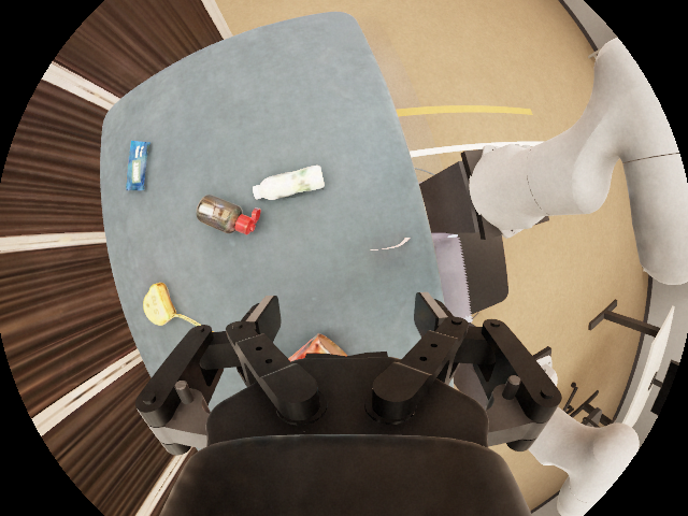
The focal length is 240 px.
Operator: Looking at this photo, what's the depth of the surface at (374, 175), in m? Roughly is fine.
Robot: 0.39 m
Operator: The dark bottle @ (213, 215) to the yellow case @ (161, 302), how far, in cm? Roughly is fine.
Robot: 21 cm
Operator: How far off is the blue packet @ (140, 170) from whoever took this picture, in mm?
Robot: 354 mm
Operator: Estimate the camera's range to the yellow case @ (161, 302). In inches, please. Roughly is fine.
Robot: 15 in
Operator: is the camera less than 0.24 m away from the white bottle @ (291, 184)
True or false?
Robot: false
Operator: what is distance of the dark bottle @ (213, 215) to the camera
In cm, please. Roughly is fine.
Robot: 34 cm
